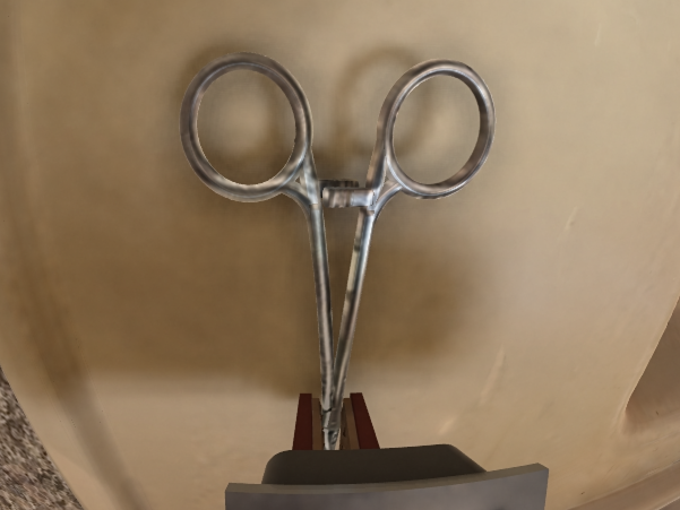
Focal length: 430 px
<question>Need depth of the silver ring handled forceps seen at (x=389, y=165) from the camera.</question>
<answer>8.2 cm</answer>
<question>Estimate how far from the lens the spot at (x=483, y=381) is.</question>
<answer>15.5 cm</answer>
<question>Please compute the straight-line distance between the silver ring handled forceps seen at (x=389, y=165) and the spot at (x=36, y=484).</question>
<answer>20.6 cm</answer>
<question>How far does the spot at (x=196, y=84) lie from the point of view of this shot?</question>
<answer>6.9 cm</answer>
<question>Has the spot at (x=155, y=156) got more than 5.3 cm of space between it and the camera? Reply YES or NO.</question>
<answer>YES</answer>
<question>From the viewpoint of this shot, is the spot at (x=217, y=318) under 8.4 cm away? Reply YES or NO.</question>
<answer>NO</answer>
